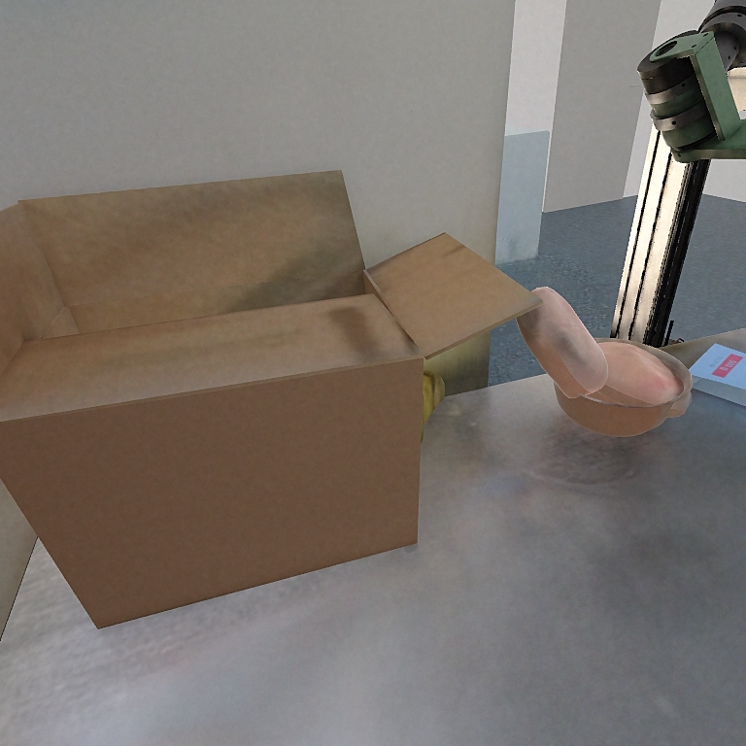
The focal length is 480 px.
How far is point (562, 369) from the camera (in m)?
0.60
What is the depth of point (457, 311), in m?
0.46
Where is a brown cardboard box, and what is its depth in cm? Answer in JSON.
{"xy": [244, 428], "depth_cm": 41.2}
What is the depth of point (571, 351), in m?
0.59
